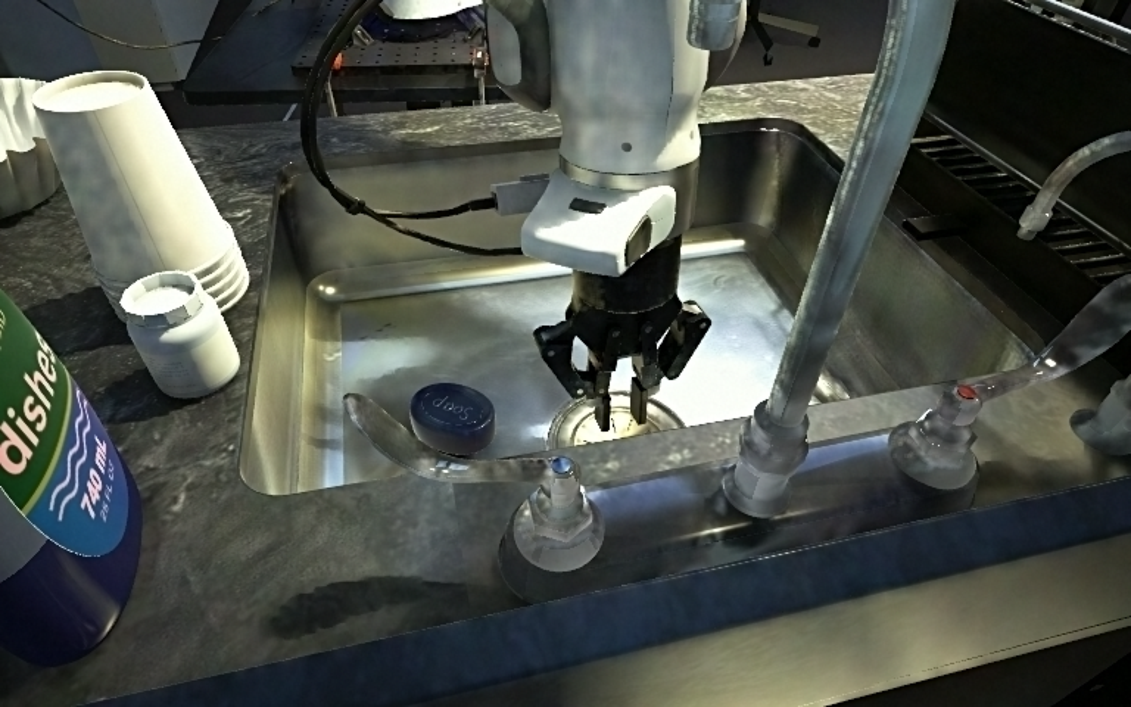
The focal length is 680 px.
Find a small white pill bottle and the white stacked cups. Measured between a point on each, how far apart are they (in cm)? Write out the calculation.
Small white pill bottle: at (181, 361), depth ~ 38.5 cm
White stacked cups: at (152, 178), depth ~ 39.8 cm
Difference across the image ~ 11.0 cm
Depth difference = 39.8 - 38.5 = 1.3 cm
Straight-line distance = sqrt(difference across the image**2 + depth difference**2) = sqrt(11.0**2 + 1.3**2) = 11.1 cm
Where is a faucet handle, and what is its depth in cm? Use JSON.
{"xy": [1109, 315], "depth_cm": 33.7}
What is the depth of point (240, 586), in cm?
32.0
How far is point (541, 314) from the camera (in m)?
0.701
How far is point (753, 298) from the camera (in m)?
0.724
